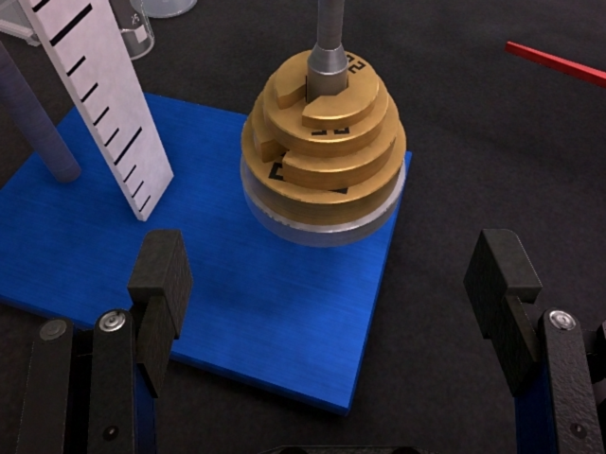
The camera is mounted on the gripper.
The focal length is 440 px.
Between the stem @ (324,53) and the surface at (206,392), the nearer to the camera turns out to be the stem @ (324,53).
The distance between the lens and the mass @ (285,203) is 0.131 m.
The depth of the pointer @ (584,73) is 0.130 m.
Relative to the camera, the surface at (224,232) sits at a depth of 0.194 m.
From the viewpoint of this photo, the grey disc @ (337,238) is 0.139 m away.
